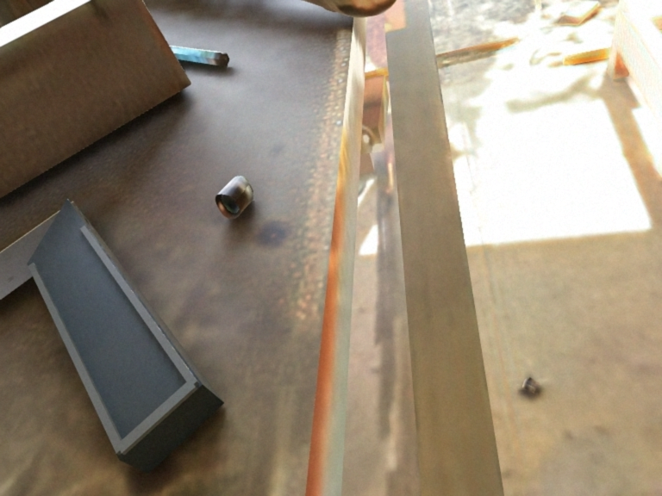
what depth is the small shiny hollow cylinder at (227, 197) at 176 millimetres
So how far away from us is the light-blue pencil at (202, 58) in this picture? 268 millimetres
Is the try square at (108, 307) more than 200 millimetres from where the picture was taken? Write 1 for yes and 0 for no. 0
